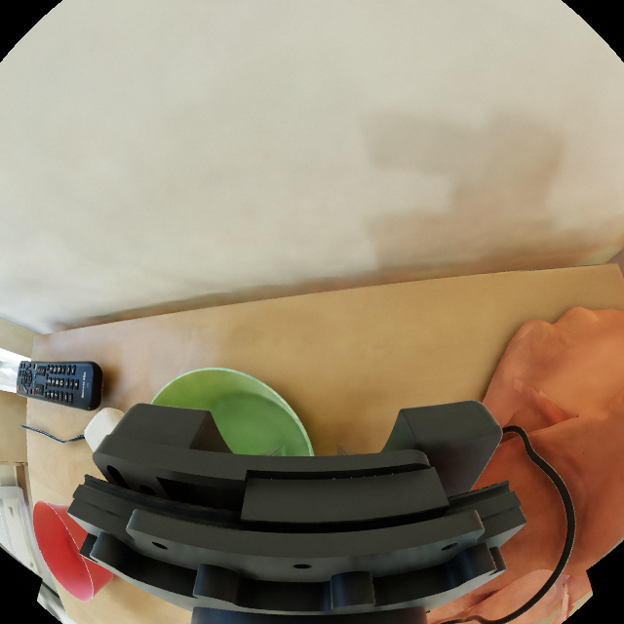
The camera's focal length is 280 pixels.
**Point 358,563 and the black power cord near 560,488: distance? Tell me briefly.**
I get 115 mm.

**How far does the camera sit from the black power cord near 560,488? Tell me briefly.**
Estimated at 64 mm.

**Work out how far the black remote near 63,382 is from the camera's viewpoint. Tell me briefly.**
It's about 198 mm away.

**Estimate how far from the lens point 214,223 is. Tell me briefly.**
163 mm from the camera.

